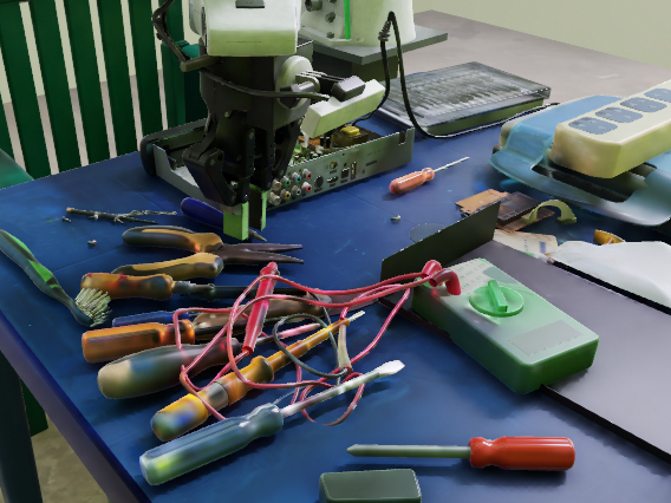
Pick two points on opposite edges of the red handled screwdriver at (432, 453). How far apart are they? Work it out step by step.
Physical span ≈ 13.5 cm
Endpoints: (349, 453), (575, 453)
Apparent span = 575 - 349 = 226 px
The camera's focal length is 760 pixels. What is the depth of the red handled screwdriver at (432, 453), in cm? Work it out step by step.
Depth = focal length · physical span / apparent span = 760 · 13.5 / 226 = 45.4 cm
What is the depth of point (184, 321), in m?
0.567
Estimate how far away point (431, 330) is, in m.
0.582
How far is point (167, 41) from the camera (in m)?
0.568
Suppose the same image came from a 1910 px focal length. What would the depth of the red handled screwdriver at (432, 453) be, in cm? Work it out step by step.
Depth = focal length · physical span / apparent span = 1910 · 13.5 / 226 = 114.1 cm
